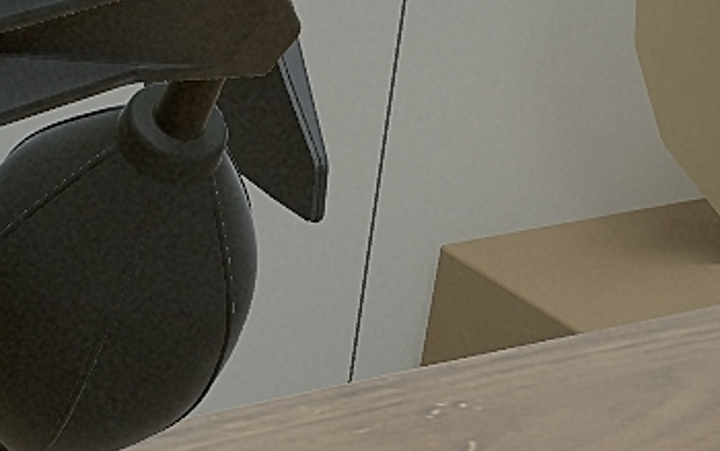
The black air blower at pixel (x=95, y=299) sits 38 cm from the camera.
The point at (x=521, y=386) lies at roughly 71 cm from the camera.
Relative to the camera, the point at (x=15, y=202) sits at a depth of 39 cm.
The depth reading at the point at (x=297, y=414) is 67 cm.
